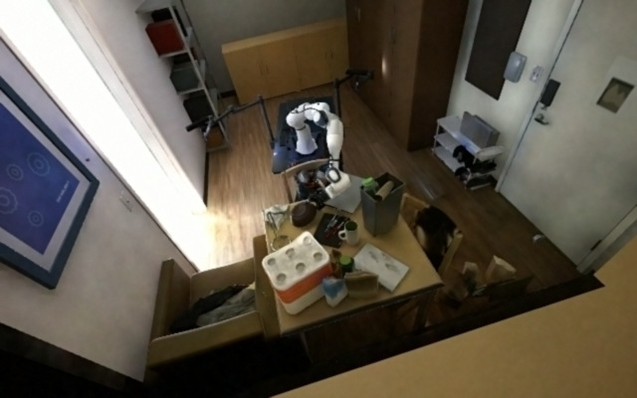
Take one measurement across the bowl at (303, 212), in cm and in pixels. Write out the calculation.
Physical size ≈ 19.4 cm
Endpoints: (292, 224), (312, 204)
Apparent size = √((312 - 292)² + (224 - 204)²) = 28 px
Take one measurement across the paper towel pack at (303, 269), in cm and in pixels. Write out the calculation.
Physical size ≈ 30.7 cm
Endpoints: (273, 289), (328, 254)
Apparent size = √((328 - 273)² + (289 - 254)²) = 65 px
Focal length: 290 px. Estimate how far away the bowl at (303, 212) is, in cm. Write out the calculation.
Depth = focal length · physical size / apparent size = 290 · 19.4 / 28 = 200.9 cm
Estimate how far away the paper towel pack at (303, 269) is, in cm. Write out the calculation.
Depth = focal length · physical size / apparent size = 290 · 30.7 / 65 = 137.0 cm
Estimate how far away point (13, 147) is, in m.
1.109
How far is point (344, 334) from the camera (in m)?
2.171
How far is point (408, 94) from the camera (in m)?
3.063
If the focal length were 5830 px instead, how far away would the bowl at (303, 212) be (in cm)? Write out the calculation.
Depth = focal length · physical size / apparent size = 5830 · 19.4 / 28 = 4039.4 cm
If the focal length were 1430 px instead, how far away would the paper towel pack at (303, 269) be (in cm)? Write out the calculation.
Depth = focal length · physical size / apparent size = 1430 · 30.7 / 65 = 675.4 cm
